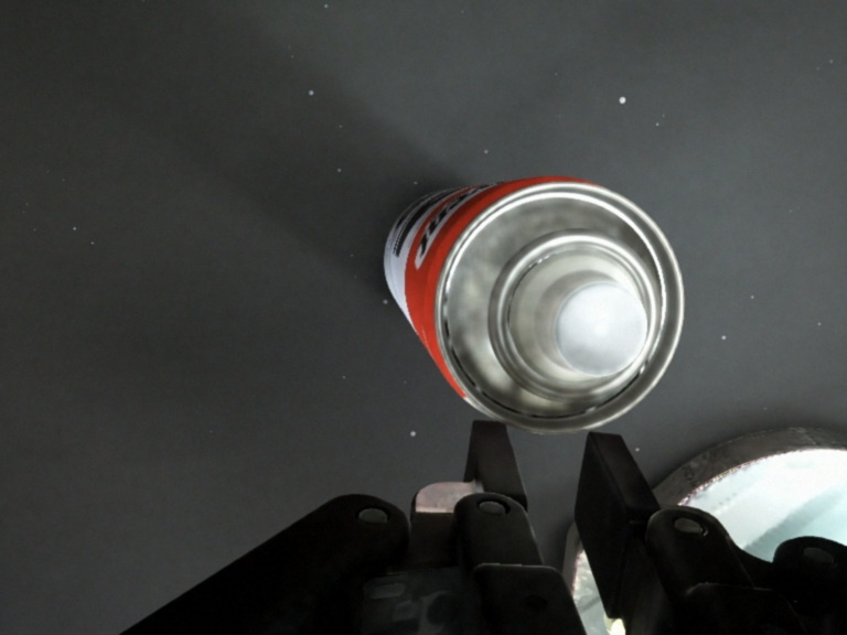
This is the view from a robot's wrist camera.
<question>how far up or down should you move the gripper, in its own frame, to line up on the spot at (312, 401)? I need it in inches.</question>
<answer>1.5 inches down</answer>
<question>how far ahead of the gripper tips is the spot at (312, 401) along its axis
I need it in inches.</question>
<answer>~5.4 inches</answer>
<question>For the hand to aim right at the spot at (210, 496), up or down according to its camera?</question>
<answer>down</answer>
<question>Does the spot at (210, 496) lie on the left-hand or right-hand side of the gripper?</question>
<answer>left</answer>
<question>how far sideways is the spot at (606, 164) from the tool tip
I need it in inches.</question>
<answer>1.6 inches to the right</answer>
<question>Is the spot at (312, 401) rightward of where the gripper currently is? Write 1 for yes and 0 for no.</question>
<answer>0</answer>
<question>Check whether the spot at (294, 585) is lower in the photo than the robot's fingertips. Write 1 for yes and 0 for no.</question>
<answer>1</answer>
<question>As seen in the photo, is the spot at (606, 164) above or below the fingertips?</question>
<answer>above</answer>
